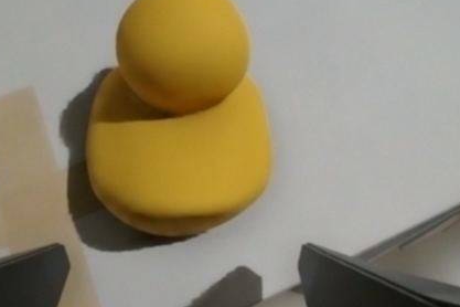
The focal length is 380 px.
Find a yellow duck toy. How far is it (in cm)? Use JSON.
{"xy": [185, 62], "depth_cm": 11.2}
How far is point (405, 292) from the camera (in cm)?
6.3
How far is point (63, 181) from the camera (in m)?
0.16
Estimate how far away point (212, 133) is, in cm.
13.1
